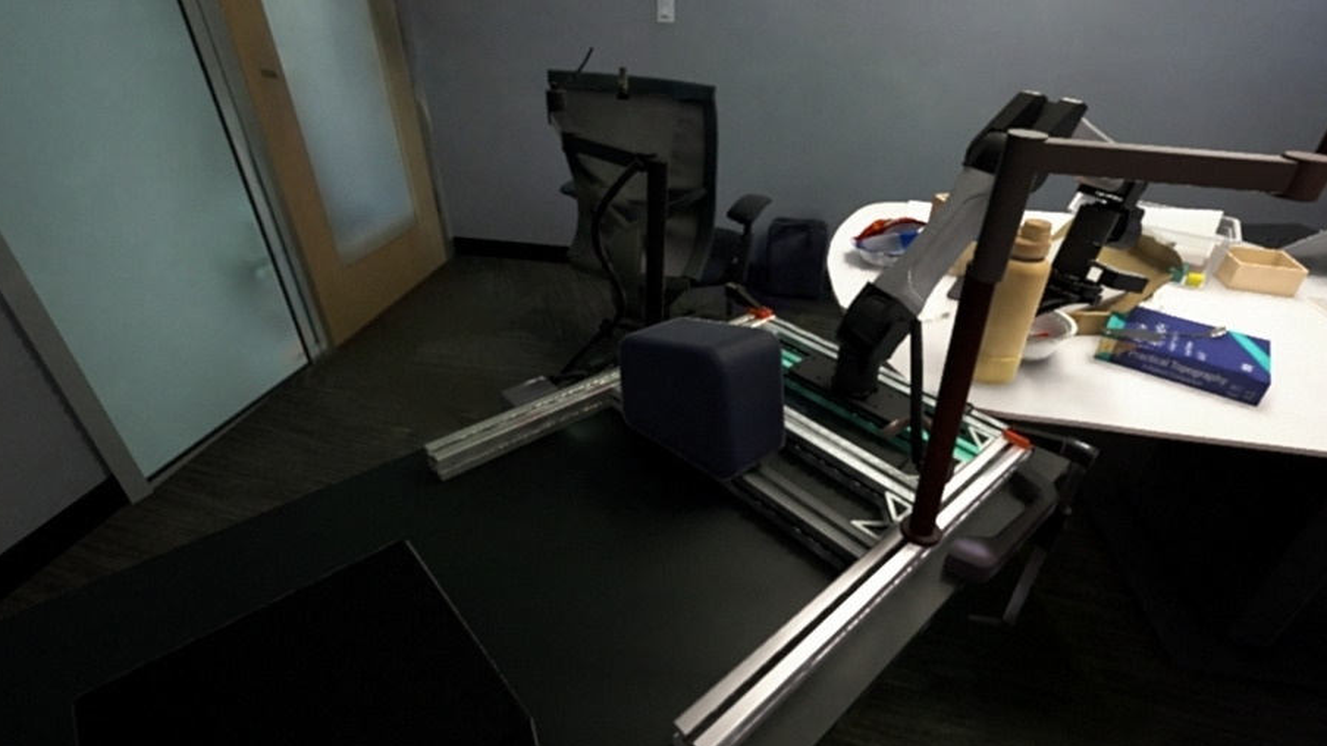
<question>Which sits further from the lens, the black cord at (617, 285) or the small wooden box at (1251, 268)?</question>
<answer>the small wooden box</answer>
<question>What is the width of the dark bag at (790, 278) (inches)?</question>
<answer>about 10.8 in</answer>
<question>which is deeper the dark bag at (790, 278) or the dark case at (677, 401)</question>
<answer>the dark bag</answer>
